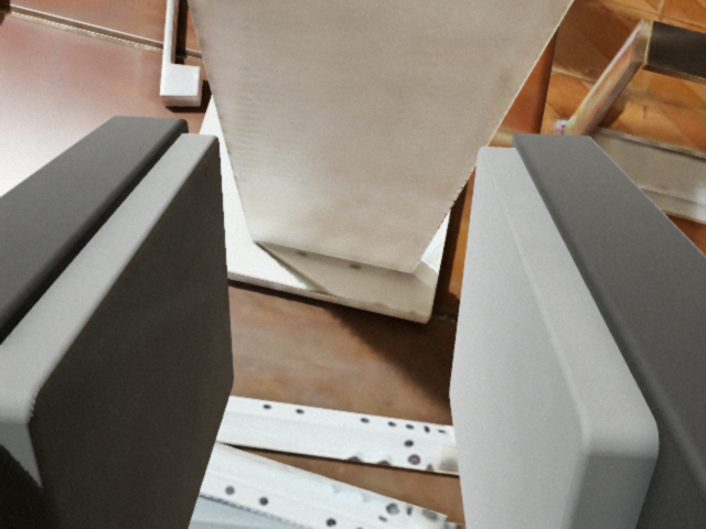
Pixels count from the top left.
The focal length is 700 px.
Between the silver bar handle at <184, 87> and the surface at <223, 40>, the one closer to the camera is the surface at <223, 40>.
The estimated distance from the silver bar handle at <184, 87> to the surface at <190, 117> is 19 mm.
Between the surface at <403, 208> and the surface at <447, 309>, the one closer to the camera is the surface at <403, 208>.
